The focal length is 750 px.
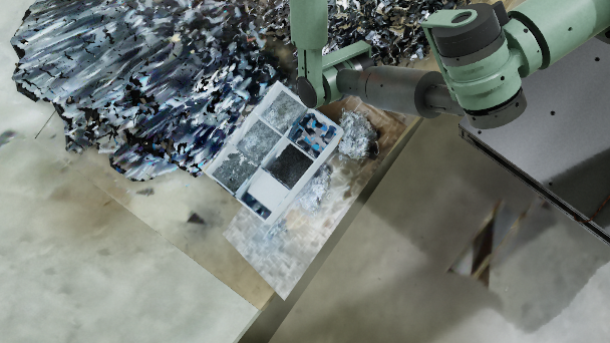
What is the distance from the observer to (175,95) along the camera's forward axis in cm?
154.1

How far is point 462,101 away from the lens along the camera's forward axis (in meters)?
1.03

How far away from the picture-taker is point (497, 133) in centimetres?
201.7

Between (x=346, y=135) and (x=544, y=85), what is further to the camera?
(x=544, y=85)

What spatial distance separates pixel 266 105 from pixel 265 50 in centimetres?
12.8

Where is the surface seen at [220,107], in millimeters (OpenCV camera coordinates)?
(-174, -131, 1545)

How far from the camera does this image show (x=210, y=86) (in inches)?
59.60

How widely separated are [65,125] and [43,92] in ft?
0.29

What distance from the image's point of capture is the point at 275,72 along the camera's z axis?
5.140 feet

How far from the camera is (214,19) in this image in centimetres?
160.0

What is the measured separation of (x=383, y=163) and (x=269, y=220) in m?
1.02

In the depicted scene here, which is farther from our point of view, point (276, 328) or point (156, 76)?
point (276, 328)

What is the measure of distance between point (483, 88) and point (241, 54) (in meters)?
0.69

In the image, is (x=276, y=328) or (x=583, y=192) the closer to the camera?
(x=583, y=192)

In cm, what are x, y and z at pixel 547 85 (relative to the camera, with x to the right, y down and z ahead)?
(64.7, -22.9, 201.8)

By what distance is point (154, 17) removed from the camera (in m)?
1.58

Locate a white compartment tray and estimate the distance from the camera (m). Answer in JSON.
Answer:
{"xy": [266, 206], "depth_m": 1.524}

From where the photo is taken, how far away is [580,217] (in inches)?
79.41
